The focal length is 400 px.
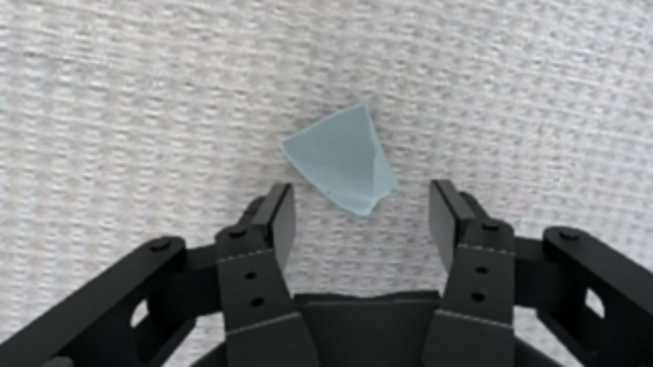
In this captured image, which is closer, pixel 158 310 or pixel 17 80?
pixel 158 310

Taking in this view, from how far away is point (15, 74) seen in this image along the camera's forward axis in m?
0.169

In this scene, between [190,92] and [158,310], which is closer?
[158,310]

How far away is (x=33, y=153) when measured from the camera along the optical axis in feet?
0.596

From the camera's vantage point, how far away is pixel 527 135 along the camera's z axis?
0.661 ft

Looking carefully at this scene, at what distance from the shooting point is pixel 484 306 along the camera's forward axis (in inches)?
2.75

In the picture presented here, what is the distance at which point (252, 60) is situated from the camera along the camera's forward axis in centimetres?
17.5

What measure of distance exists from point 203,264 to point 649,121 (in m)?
0.240

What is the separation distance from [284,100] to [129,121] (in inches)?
2.66

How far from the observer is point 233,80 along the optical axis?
0.177 m

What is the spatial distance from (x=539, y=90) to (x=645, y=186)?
0.309 feet

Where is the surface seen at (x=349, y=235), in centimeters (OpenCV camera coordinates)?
(1.4, 2.5, 20.9)

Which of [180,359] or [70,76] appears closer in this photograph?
[70,76]

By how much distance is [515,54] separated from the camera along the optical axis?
186mm

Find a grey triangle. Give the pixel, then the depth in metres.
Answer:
(349,182), 0.173 metres

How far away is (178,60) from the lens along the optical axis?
0.172 meters

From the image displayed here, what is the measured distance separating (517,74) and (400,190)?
83 mm

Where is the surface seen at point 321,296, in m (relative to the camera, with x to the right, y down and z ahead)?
(0.000, 0.023, 0.088)
